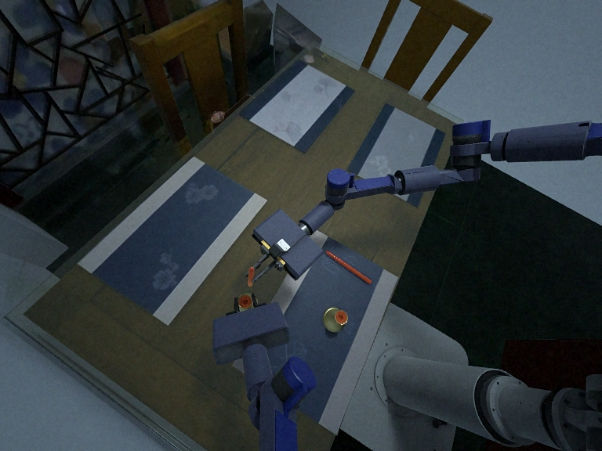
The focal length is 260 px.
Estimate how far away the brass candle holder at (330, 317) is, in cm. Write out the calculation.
Real size: about 6.5 cm
Edges: (323, 314), (344, 325)
Size in pixels = sqrt((344 - 323)^2 + (325 - 314)^2) = 24 px
Distance = focal length * real size / size in pixels = 260 * 6.5 / 24 = 70.4 cm
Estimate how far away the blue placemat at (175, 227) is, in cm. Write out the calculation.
Real size: about 45.5 cm
Edges: (122, 295), (220, 171)
Size in pixels = sqrt((220 - 122)^2 + (295 - 171)^2) = 158 px
Distance = focal length * real size / size in pixels = 260 * 45.5 / 158 = 74.9 cm
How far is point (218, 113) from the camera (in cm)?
112.6
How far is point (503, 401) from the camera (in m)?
0.589
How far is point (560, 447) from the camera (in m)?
0.468
